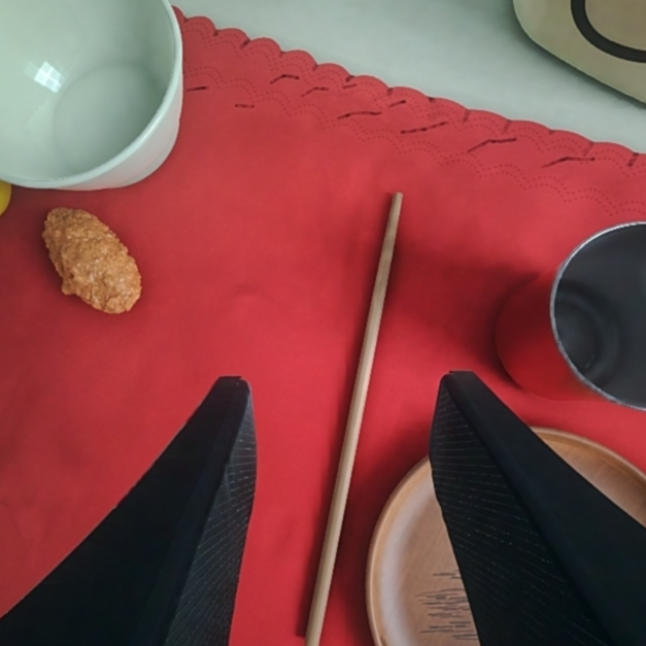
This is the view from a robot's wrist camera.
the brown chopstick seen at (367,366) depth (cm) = 23.4
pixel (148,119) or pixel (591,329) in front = pixel (591,329)
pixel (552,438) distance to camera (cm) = 21.5
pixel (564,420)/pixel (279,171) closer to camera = pixel (564,420)
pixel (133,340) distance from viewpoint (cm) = 25.8
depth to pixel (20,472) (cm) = 25.3
